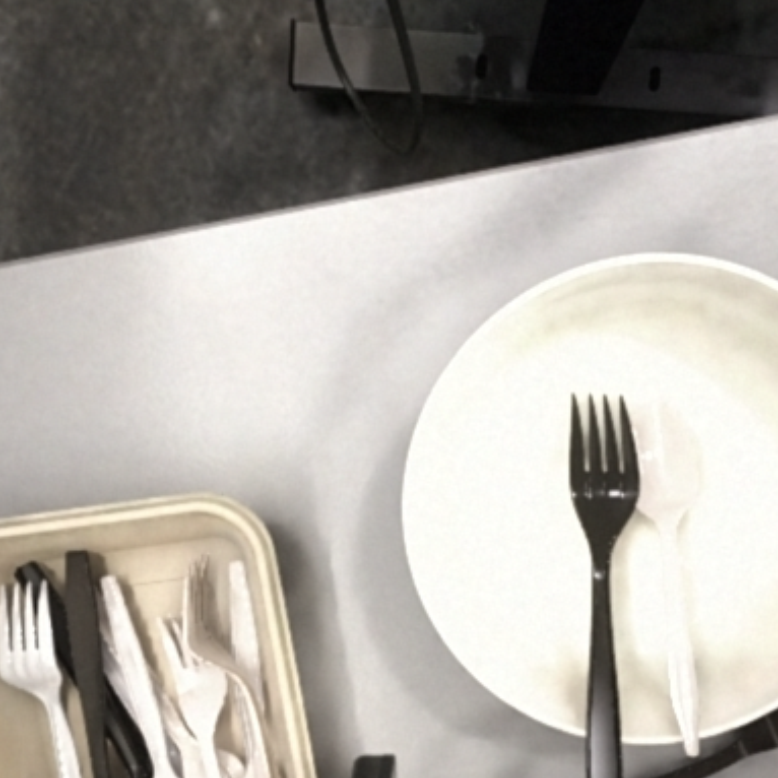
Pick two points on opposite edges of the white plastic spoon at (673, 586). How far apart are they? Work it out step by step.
Physical size ≈ 14.1 cm
Edges: (661, 402), (685, 749)
Size in pixels = √((685 − 661)² + (749 − 402)²) = 348 px
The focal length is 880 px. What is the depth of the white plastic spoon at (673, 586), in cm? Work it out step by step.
Depth = focal length × physical size / size in pixels = 880 × 14.1 / 348 = 35.7 cm
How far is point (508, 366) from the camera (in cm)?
34.8
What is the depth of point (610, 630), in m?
0.334
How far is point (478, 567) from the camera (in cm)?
36.4
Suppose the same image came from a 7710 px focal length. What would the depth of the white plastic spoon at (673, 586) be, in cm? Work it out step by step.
Depth = focal length × physical size / size in pixels = 7710 × 14.1 / 348 = 312.4 cm
